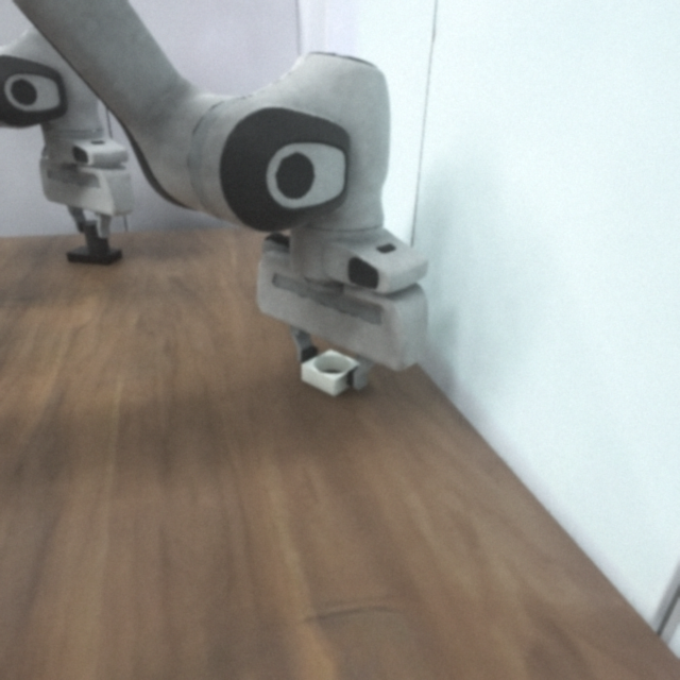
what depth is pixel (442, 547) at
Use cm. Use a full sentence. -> The distance from the camera to pixel (442, 547) is 35.2 centimetres.
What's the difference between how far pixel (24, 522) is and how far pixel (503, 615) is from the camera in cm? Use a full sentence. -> Along the viewing axis, pixel (24, 522) lies beyond pixel (503, 615) by 5.2 centimetres.
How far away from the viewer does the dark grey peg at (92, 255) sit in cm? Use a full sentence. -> The depth of the dark grey peg at (92, 255) is 85.7 centimetres.
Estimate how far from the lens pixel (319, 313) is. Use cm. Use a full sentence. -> Looking through the camera, pixel (319, 313) is about 49.9 centimetres away.
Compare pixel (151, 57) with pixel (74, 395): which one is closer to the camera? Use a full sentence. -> When pixel (151, 57) and pixel (74, 395) are compared by distance to the camera, the closer is pixel (151, 57).
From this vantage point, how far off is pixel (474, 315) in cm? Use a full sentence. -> The estimated depth of pixel (474, 315) from the camera is 48.0 centimetres.
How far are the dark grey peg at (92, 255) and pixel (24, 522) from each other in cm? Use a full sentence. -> The Euclidean distance from the dark grey peg at (92, 255) to pixel (24, 522) measures 60.2 centimetres.
